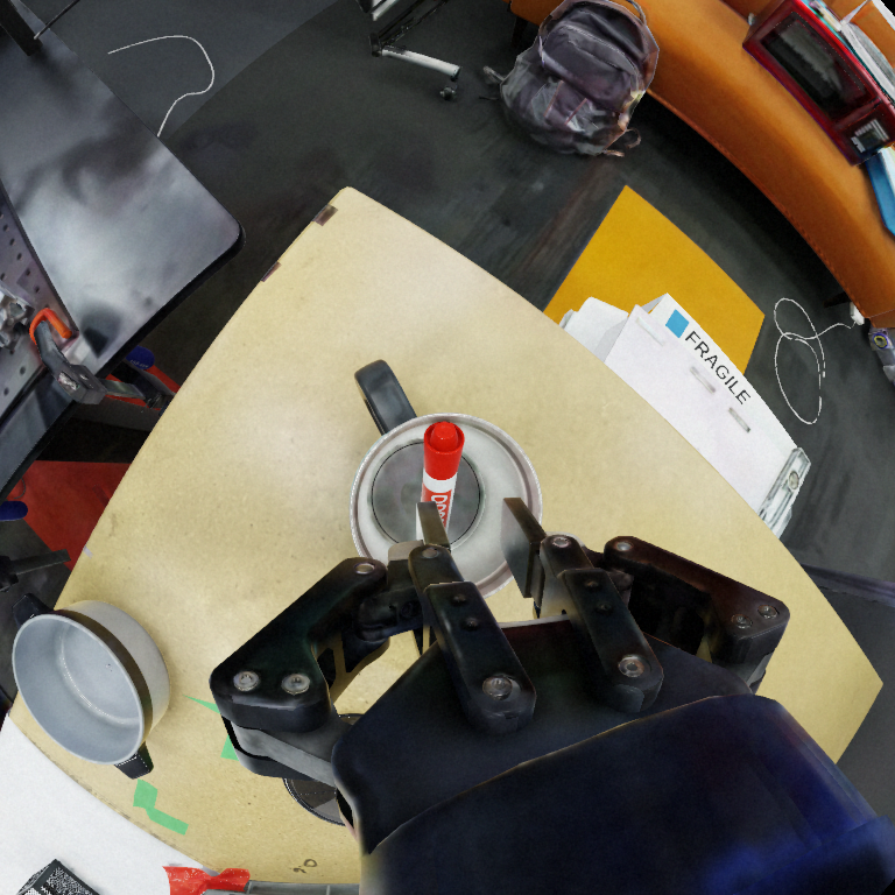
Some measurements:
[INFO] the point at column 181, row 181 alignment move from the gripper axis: left 0.199 m; up 0.200 m
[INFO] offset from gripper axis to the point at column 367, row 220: left 0.042 m; up 0.150 m
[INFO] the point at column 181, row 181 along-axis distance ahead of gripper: 0.210 m
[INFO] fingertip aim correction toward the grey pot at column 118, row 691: left 0.252 m; down 0.204 m
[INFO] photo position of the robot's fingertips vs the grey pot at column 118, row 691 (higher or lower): higher
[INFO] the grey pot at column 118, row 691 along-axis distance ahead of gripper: 0.079 m
